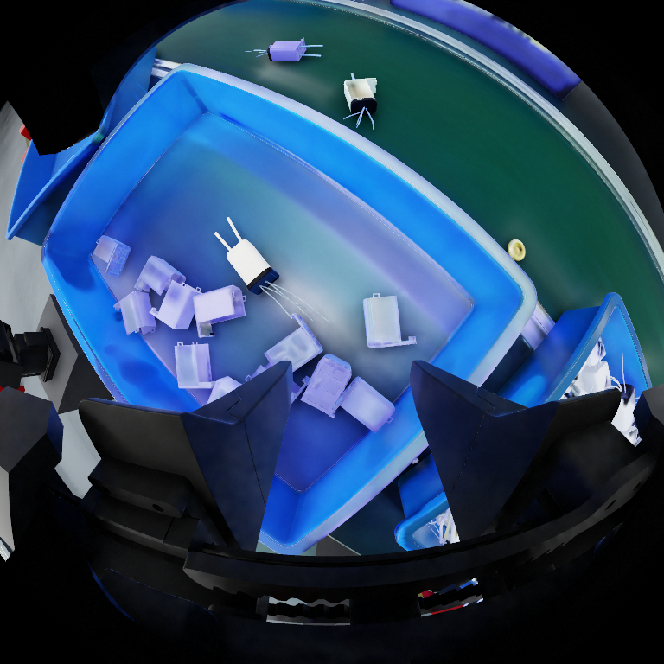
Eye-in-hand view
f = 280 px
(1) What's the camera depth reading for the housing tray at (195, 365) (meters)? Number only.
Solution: 0.222
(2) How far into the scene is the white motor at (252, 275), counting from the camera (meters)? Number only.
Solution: 0.220
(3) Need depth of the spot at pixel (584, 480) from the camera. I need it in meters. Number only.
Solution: 0.029
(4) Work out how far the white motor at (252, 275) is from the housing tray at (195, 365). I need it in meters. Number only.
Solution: 0.094
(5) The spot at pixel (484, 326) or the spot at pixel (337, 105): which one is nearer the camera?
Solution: spot at pixel (484, 326)
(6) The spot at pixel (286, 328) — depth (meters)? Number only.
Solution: 0.245
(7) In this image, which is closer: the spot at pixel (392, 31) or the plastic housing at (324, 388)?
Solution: plastic housing at (324, 388)
